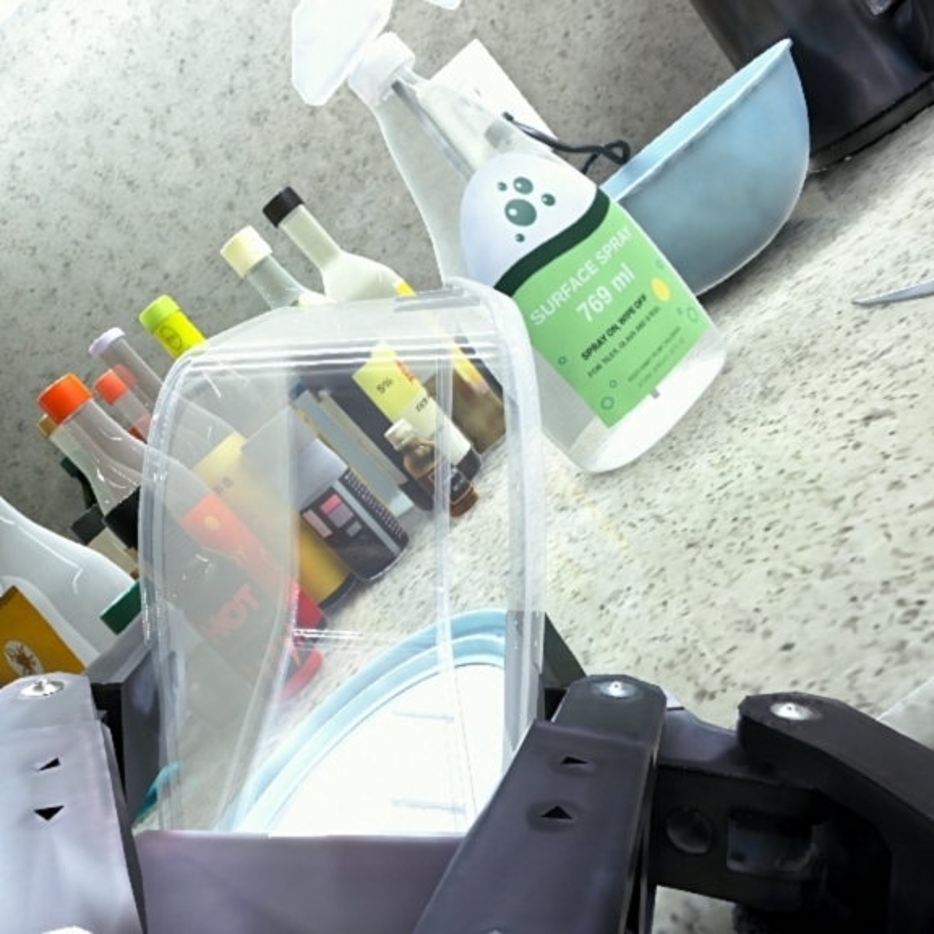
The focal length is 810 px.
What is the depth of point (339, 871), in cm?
6.8
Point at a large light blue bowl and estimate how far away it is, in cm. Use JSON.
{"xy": [720, 148], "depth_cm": 47.9}
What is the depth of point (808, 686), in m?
0.200
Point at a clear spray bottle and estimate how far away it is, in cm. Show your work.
Position in the image: (490, 219)
Edge pixels: (430, 81), (666, 435)
Span in pixels = √((666 - 430)² + (435 - 81)²) = 425 px
Real span ≈ 20.8 cm
Distance = focal length · real span / span in pixels = 810 · 20.8 / 425 = 39.6 cm
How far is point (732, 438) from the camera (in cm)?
34.6
